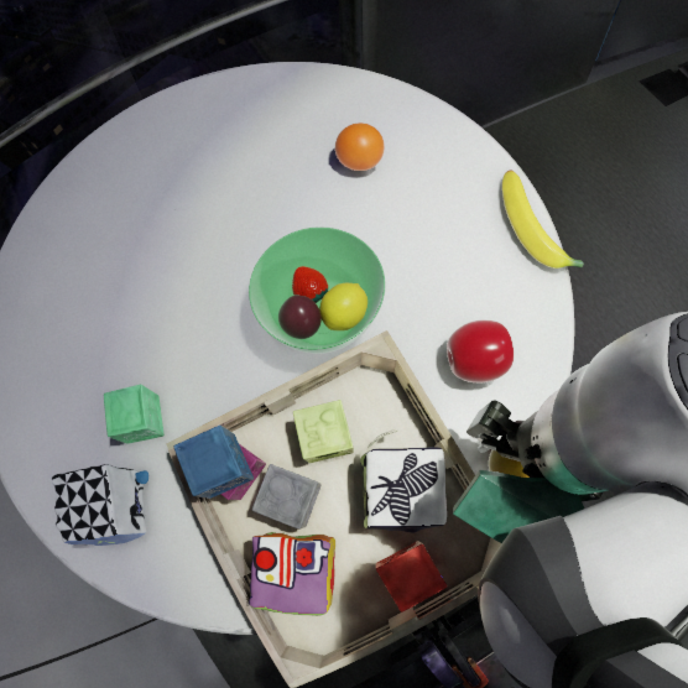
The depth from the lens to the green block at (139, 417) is 51.2 centimeters.
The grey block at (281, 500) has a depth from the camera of 47.2 centimeters.
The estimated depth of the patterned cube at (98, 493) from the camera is 45.3 centimeters.
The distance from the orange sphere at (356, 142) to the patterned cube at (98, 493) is 54.6 centimeters.
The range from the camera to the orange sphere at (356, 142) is 61.7 centimeters.
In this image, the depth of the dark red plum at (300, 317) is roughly 53.9 centimeters.
